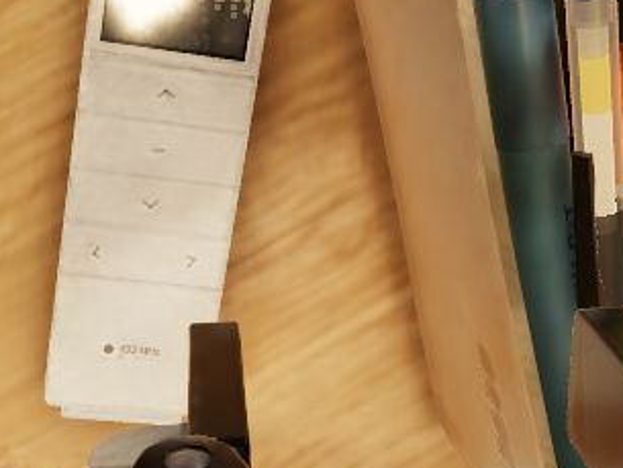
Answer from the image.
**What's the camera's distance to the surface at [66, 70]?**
11.2 inches

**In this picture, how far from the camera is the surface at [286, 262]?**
12.3 inches

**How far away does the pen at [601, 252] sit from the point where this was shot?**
9.8 inches

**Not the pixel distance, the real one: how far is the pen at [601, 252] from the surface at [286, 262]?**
3.7 inches

